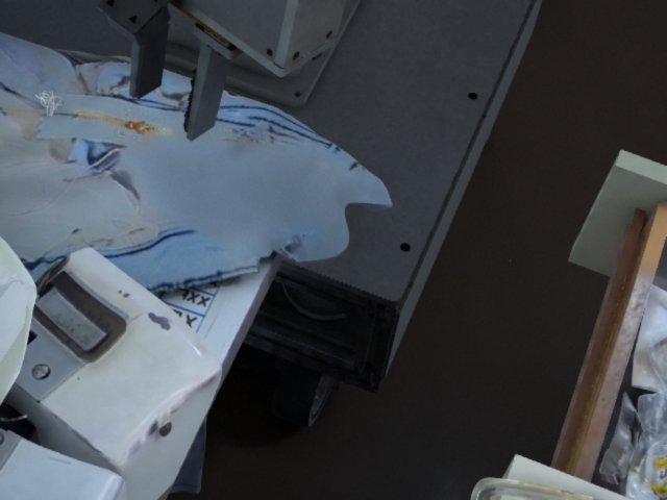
What's the extra depth of the spot at pixel x=346, y=471 beyond the spot at pixel x=173, y=321?
[a] 0.9 m
[b] 1.7 m
[c] 0.5 m
a
Find the depth of the spot at pixel x=187, y=379.
[a] 0.7 m
[b] 0.5 m
a
the depth at the spot at pixel x=415, y=374?
[a] 3.5 m
[b] 1.6 m
b
How far off is the spot at pixel x=324, y=133 from whoever took this picture?
[a] 3.7 m
[b] 1.3 m
[c] 2.2 m
b
distance from camera to the spot at pixel x=138, y=138?
[a] 1.4 m
[b] 0.8 m
b
How far away from the viewer does the spot at pixel x=388, y=398 sit?
[a] 6.4 m
[b] 3.2 m
[c] 12.8 m
[d] 1.6 m
d
From the spot at pixel x=138, y=138, how far is the spot at pixel x=346, y=471?
[a] 0.8 m
[b] 1.3 m
a
